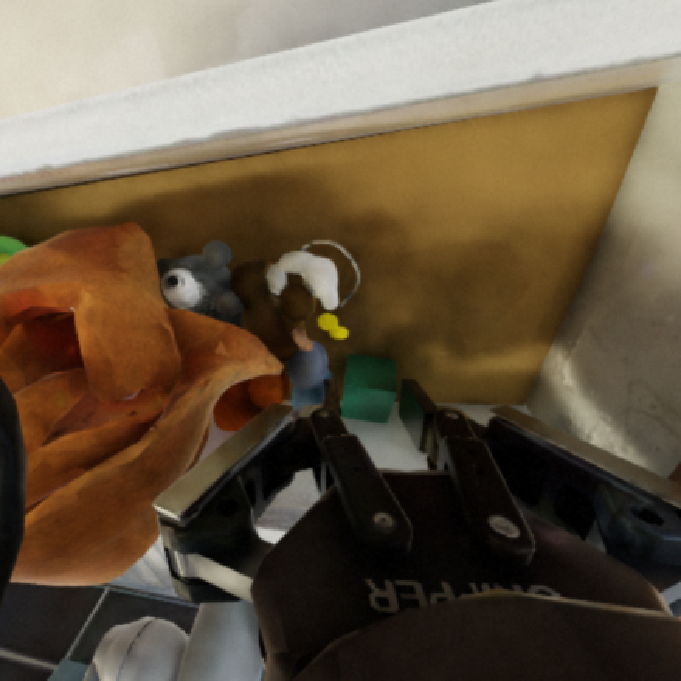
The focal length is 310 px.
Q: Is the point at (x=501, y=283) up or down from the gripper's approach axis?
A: up
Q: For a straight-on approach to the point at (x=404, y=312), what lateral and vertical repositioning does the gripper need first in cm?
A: right 2.0 and up 4.1
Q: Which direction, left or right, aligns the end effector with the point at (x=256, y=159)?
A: left
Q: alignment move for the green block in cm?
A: right 0.6 and up 0.3
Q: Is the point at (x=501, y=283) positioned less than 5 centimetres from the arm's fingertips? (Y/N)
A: N.
